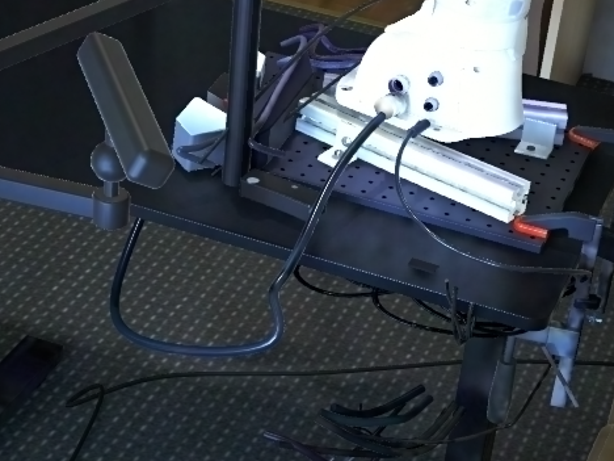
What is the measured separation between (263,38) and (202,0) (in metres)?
0.145

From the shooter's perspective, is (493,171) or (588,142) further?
(588,142)

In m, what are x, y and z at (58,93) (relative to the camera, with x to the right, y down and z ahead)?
(-0.312, -0.171, 2.042)

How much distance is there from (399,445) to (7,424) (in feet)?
3.112

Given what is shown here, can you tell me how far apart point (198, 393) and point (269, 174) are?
1005 mm

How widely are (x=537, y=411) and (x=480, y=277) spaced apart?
111.5cm

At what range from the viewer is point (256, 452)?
2660mm

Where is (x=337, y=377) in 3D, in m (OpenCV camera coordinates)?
(0.054, 0.259, 2.862)

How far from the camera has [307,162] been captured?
1935mm

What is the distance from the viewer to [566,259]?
181.9 cm

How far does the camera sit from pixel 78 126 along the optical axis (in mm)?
1971

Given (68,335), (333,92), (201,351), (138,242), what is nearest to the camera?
(201,351)

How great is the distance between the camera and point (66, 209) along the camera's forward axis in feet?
4.236

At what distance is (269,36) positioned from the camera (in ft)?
7.418

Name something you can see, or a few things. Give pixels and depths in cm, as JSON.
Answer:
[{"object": "cable", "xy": [492, 264], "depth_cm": 170.9}]

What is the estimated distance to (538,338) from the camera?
1901 millimetres

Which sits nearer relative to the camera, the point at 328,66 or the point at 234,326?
the point at 328,66

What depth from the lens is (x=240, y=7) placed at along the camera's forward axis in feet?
5.782
